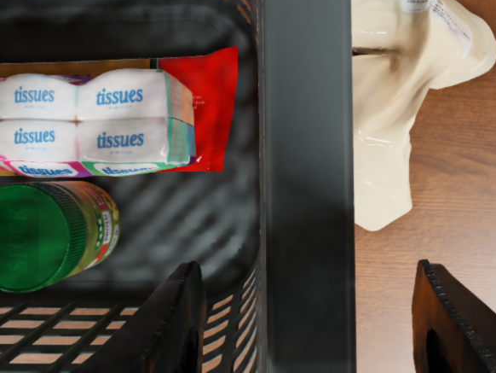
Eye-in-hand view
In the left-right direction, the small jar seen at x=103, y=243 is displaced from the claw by 134 mm to the left.
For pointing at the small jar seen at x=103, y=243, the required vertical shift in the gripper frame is down.
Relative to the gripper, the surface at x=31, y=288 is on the left.
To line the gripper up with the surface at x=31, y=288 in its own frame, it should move 158 mm to the left and 131 mm down.
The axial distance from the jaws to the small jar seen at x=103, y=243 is 179 mm.
